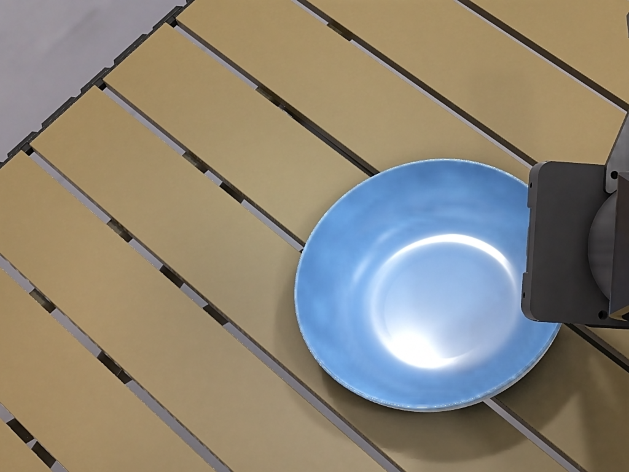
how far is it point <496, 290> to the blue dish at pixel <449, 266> 2.8 cm
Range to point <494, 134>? 86.0 cm
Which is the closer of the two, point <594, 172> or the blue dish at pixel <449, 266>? point <594, 172>
